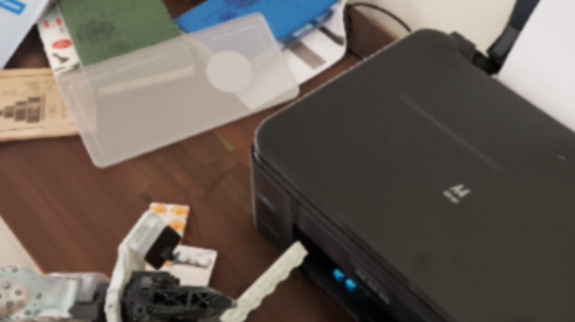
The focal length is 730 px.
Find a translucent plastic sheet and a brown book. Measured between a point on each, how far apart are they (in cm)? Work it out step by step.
Translucent plastic sheet: pixel (243, 71), depth ≈ 100.9 cm
Brown book: pixel (34, 97), depth ≈ 98.2 cm
Gap in the image plane ≈ 28.1 cm
Depth gap = 100.9 - 98.2 = 2.7 cm
Straight-line distance = sqrt(gap in the image plane^2 + depth gap^2) = sqrt(28.1^2 + 2.7^2) = 28.2 cm
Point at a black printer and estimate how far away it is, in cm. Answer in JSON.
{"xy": [428, 229], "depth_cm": 68.9}
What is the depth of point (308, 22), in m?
1.080
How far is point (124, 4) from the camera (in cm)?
106.7
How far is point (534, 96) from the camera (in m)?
0.841
